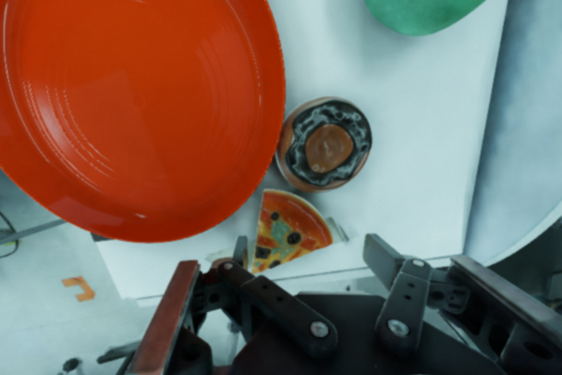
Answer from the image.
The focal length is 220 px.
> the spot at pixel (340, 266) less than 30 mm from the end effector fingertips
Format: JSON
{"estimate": false}
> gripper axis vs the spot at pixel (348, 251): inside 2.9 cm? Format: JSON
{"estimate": false}
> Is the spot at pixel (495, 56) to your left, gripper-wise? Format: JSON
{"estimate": false}
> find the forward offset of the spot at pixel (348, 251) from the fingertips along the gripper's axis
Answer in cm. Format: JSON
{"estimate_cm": 0.6}
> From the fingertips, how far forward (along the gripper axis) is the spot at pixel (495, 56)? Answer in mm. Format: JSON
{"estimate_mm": 6}
